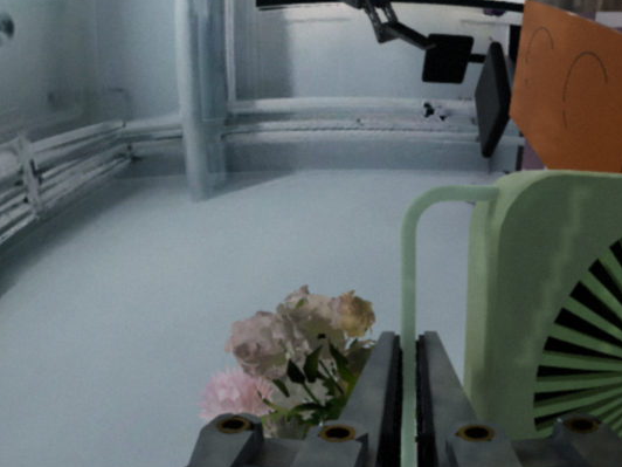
From where this photo was taken, how far away is point <316, 314>?
A) 68.3 centimeters B) 33.3 centimeters C) 140.2 centimeters D) 287.7 centimeters
B)
Let me know whether point <580, 198> is farther from the camera than 20 centimeters.
A) No B) Yes
A)
Distance to point <354, 351> exceeds distance to point <419, 385> by how much?
A) 12.3 centimeters B) 50.8 centimeters C) 6.1 centimeters D) 25.0 centimeters
D)
Find the distance between point <508, 102> and the camera.
A) 72.7 centimeters B) 154.3 centimeters
B)
camera to point <492, 116> distance pls
A) 168.5 centimeters B) 79.8 centimeters C) 37.8 centimeters D) 17.9 centimeters
A)
Work out how far point <529, 95> is from the camera's viewpoint.
A) 9.5 centimeters B) 36.3 centimeters C) 4.9 centimeters D) 18.6 centimeters
B)
How far off is point <316, 314> from point <580, 198>?
A) 25.1 centimeters B) 97.5 centimeters C) 49.5 centimeters
A)
